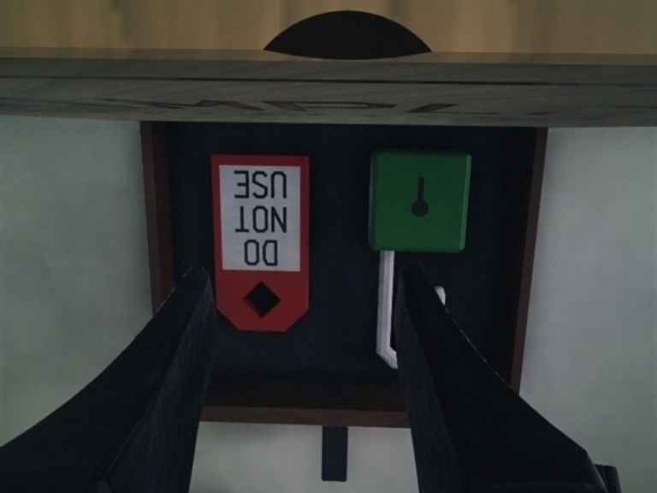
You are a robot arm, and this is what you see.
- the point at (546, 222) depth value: 20.4 cm
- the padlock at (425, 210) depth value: 17.7 cm
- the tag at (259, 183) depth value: 18.8 cm
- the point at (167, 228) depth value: 19.3 cm
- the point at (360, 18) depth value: 13.7 cm
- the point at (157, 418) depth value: 9.6 cm
